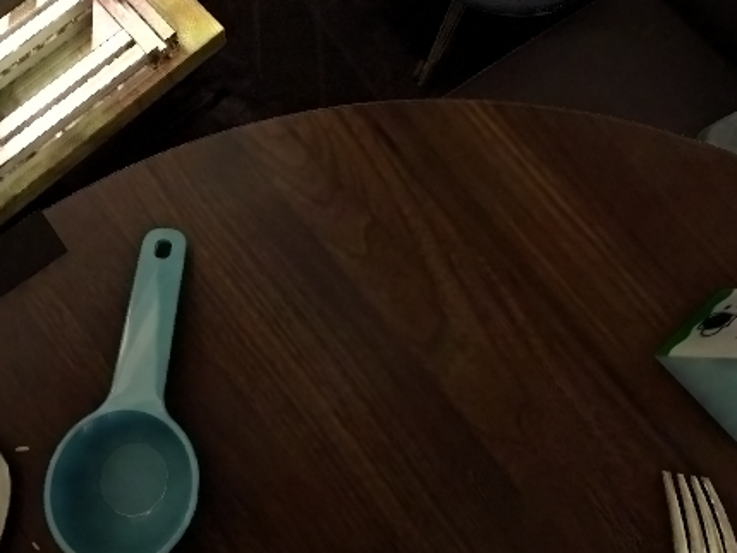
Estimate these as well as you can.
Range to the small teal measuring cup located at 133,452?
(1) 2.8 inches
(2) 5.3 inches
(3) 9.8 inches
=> 3
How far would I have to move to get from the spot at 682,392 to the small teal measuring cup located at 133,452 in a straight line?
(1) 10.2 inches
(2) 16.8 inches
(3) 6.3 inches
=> 1
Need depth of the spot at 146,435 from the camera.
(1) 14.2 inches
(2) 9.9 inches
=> 2
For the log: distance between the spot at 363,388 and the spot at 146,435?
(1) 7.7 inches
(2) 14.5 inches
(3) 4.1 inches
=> 3
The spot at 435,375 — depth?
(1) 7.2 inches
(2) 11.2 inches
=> 2
